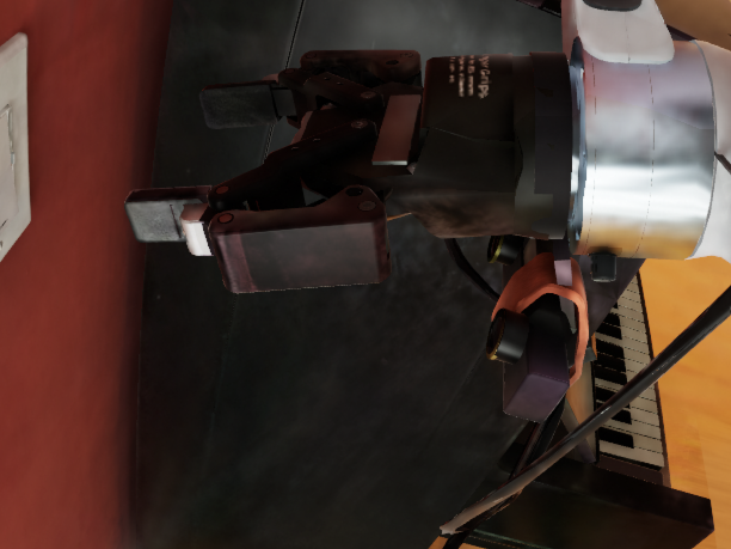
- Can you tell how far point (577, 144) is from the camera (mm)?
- 244 millimeters.
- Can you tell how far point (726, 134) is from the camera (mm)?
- 221 millimeters.
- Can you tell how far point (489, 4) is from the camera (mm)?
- 397 millimeters.
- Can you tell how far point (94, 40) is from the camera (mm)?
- 411 millimeters.
